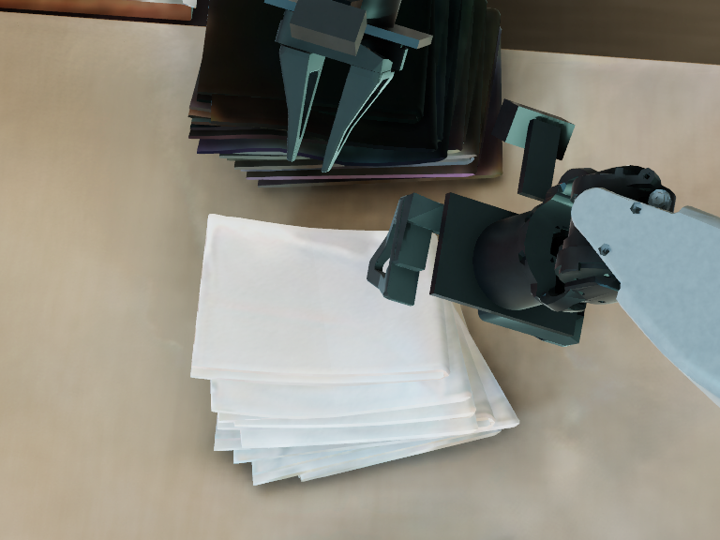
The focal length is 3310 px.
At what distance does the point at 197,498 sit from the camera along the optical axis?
2.094 m

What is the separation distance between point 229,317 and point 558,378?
9.06 inches

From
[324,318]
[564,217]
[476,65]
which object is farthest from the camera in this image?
[476,65]

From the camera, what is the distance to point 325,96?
2225 mm

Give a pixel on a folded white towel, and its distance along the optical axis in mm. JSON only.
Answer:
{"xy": [291, 466], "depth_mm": 2102}

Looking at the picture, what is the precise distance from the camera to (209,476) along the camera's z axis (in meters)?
2.107

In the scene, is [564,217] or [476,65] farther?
[476,65]

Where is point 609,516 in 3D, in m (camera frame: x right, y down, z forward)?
(0.158, 0.156, 2.100)

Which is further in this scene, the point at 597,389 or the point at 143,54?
the point at 143,54

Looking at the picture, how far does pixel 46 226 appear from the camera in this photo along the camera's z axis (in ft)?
7.401

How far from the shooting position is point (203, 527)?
207.8 cm

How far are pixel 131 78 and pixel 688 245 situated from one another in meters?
0.611

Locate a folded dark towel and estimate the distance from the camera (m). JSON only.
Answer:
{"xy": [472, 125], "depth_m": 2.294}

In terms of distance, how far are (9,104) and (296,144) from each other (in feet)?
0.958

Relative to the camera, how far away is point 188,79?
7.761 ft

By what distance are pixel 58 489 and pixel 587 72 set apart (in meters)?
0.541

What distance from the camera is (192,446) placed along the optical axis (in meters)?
2.124

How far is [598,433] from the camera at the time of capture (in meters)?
2.148

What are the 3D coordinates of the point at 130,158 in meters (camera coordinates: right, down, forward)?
(-0.159, -0.077, 2.306)
